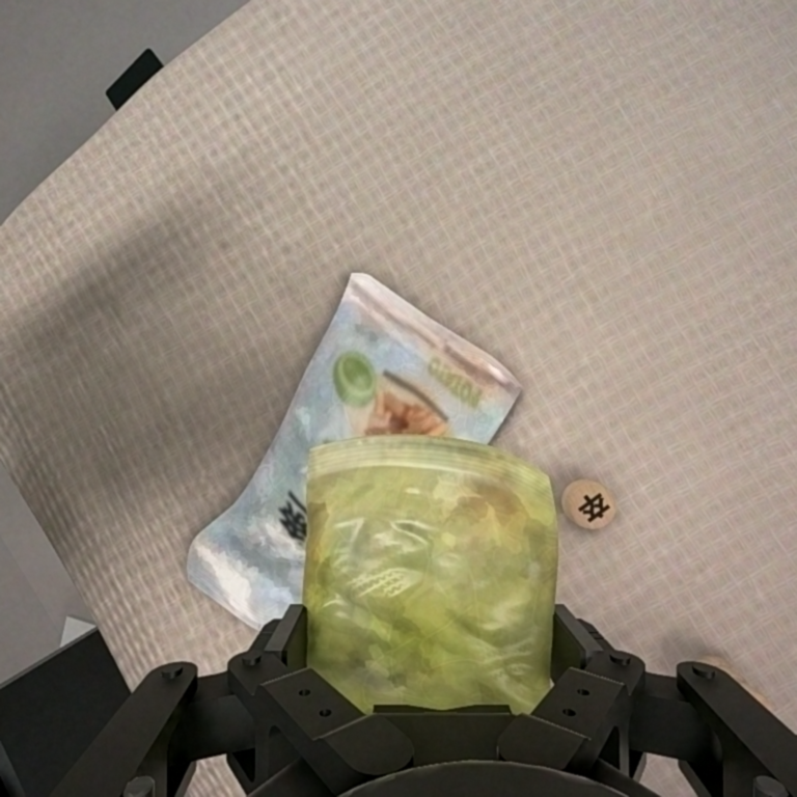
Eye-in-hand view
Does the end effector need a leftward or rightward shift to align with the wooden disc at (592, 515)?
right
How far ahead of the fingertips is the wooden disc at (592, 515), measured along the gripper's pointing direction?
0.076 m
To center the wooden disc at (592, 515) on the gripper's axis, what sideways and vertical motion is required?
0.090 m to the right, 0.024 m up
